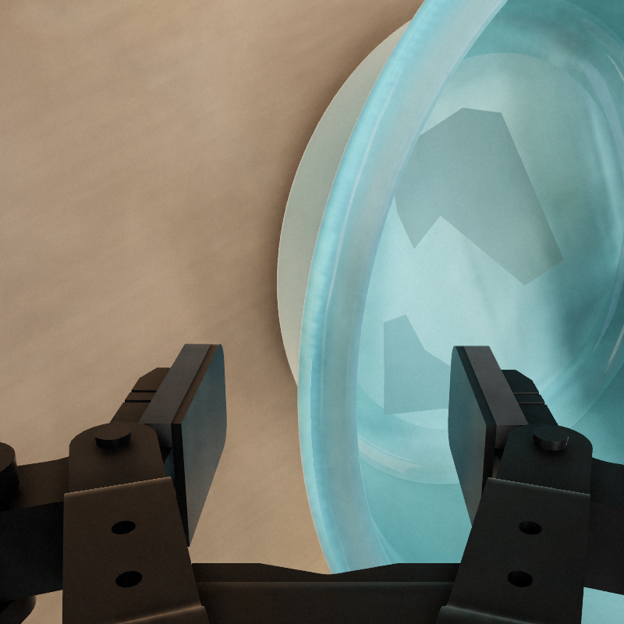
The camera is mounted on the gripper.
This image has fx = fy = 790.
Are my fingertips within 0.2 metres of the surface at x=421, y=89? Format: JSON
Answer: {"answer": true}
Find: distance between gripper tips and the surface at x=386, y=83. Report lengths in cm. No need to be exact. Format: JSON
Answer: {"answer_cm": 6}
